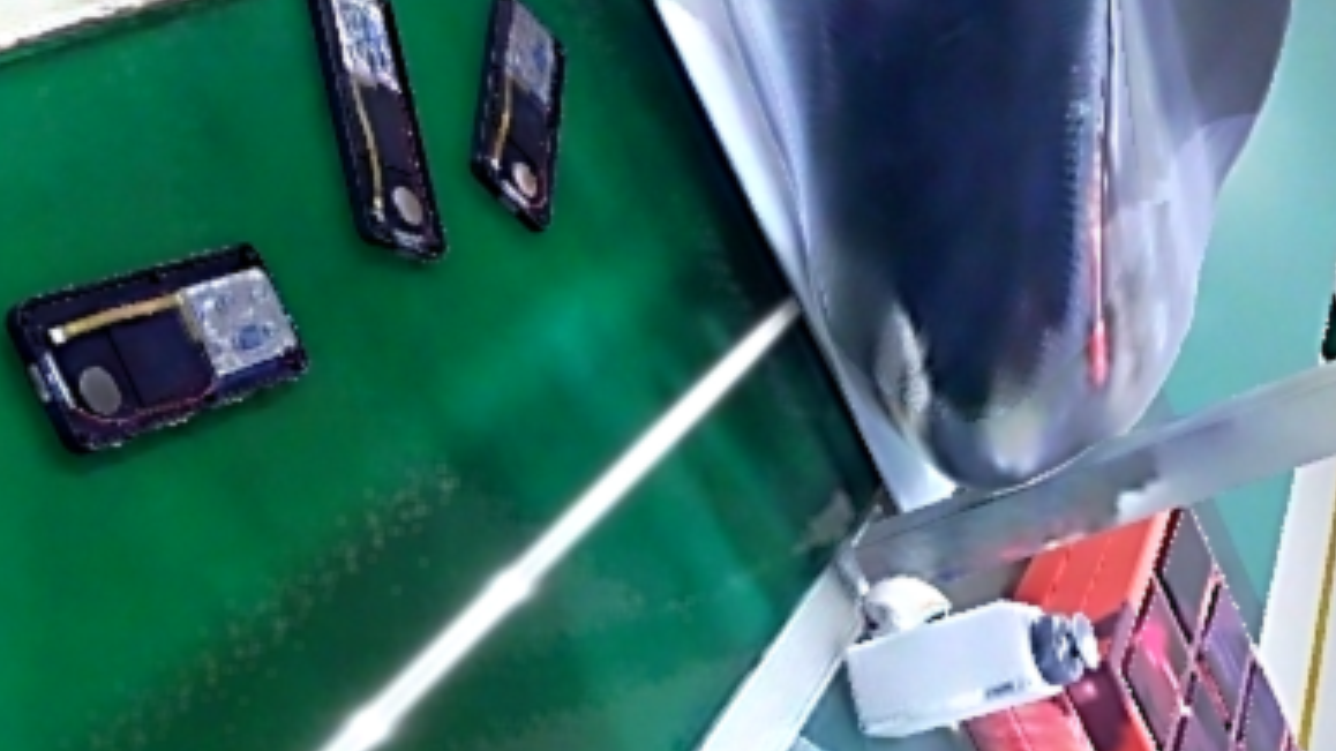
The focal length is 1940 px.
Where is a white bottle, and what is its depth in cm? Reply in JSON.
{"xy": [918, 673], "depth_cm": 105.5}
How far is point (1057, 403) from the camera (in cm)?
105.7
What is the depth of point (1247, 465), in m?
1.024
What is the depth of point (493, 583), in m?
0.830
